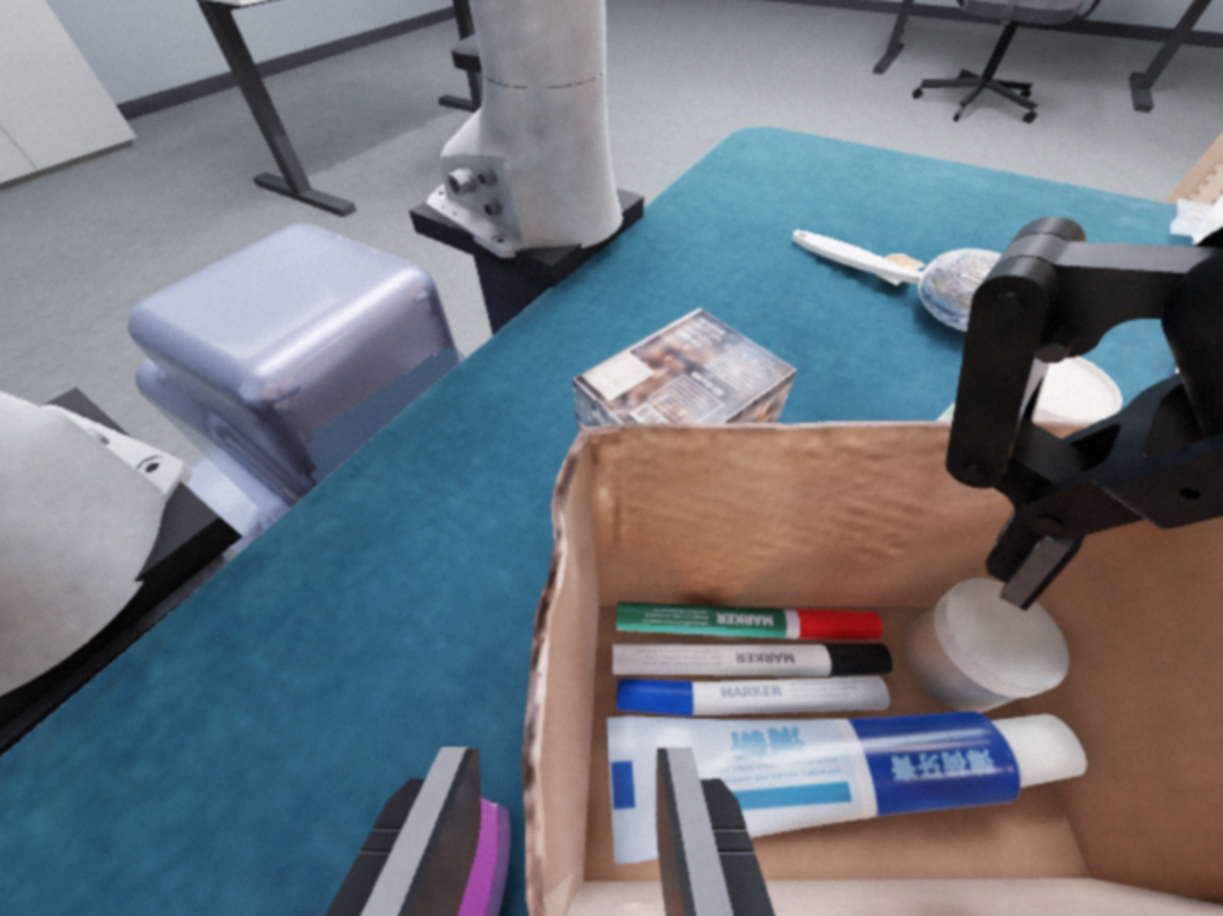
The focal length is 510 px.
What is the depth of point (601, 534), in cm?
23.2
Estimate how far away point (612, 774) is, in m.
0.240
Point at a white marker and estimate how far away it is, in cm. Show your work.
Location: (804, 693)
Opposite edges: (694, 698), (888, 692)
Size in pixels = √((888 - 694)² + (698 - 692)²) = 194 px
Physical size ≈ 9.6 cm
Distance from the camera = focal length · physical size / size in pixels = 510 · 9.6 / 194 = 25.2 cm
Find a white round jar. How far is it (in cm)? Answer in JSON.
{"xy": [940, 679], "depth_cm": 25.1}
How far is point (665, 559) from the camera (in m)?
0.250
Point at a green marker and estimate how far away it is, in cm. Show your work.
Location: (765, 627)
Opposite edges: (617, 615), (799, 624)
Size in pixels = √((799 - 617)² + (624 - 615)²) = 182 px
Physical size ≈ 9.8 cm
Distance from the camera = focal length · physical size / size in pixels = 510 · 9.8 / 182 = 27.5 cm
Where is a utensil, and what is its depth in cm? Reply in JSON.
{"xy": [948, 303], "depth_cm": 42.8}
